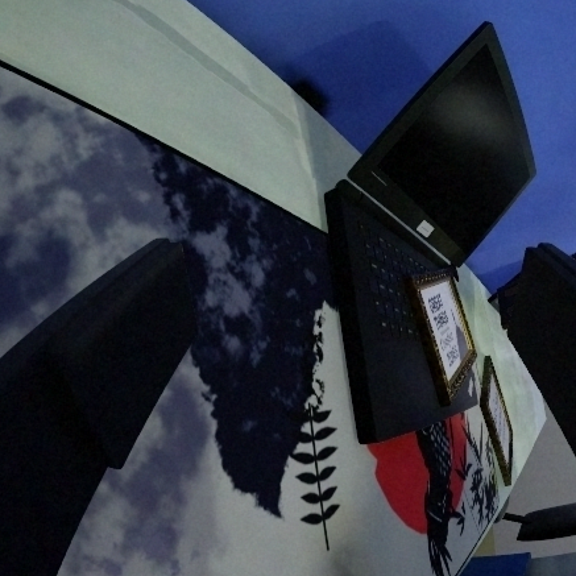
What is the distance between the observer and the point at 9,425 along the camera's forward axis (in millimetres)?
32

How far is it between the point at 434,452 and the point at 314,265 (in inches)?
10.35

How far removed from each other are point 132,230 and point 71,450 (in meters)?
0.151

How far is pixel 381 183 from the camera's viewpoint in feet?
1.132

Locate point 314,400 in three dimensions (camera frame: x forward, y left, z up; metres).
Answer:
(0.242, -0.017, -0.078)

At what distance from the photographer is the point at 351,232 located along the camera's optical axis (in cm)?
32.2

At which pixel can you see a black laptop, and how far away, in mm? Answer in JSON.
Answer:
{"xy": [440, 145], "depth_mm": 344}

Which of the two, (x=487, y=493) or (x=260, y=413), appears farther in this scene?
(x=487, y=493)

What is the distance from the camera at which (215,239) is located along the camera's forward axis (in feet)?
0.718

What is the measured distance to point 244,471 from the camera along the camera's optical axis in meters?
0.179

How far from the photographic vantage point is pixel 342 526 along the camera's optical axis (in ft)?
0.706

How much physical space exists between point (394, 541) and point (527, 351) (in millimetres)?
286

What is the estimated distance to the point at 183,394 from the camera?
6.69 inches

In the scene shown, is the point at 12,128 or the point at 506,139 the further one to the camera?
the point at 506,139

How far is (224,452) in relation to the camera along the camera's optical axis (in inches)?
6.88

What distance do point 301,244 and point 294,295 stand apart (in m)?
0.049

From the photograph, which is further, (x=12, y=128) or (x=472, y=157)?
(x=472, y=157)

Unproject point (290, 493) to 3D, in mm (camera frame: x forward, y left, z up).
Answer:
(196, 3, -124)
